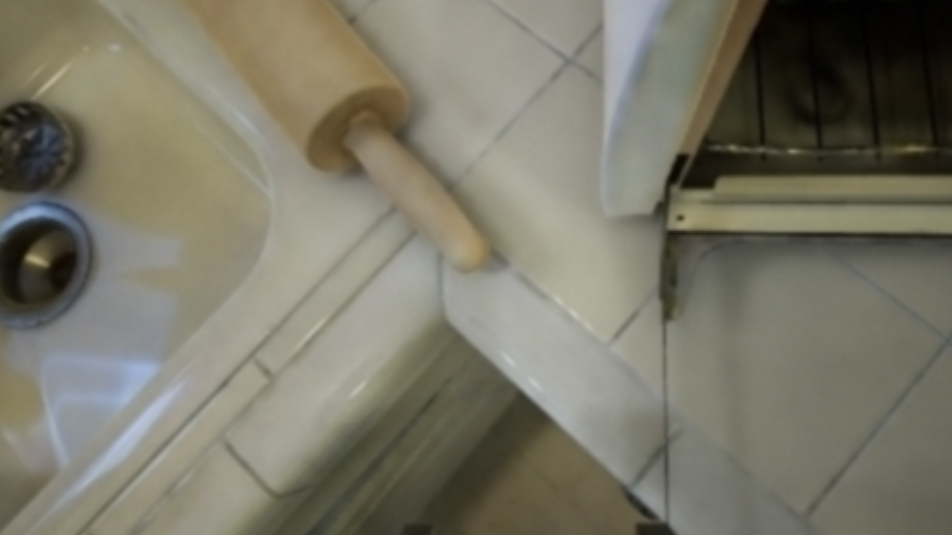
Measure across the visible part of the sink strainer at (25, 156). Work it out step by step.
Physical size ≈ 8.5 cm
Edges: (25, 100), (25, 193)
Size in the image = 193 − 100 = 93 px
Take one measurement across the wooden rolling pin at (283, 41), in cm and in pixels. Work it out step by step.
Physical size ≈ 5.7 cm
Edges: (241, 78), (329, 2)
Size in the image = √((329 − 241)² + (78 − 2)²) = 116 px
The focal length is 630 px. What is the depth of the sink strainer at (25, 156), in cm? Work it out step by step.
Distance from the camera = focal length × physical size / size in the image = 630 × 8.5 / 93 = 57.6 cm
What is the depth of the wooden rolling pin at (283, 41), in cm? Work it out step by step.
Distance from the camera = focal length × physical size / size in the image = 630 × 5.7 / 116 = 31.0 cm
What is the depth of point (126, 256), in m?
0.557
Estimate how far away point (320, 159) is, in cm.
30.0
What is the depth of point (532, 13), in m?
0.340
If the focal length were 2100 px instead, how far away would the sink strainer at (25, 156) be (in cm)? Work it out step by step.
Distance from the camera = focal length × physical size / size in the image = 2100 × 8.5 / 93 = 191.9 cm
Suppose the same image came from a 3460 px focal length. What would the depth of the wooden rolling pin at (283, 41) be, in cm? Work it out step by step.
Distance from the camera = focal length × physical size / size in the image = 3460 × 5.7 / 116 = 170.0 cm
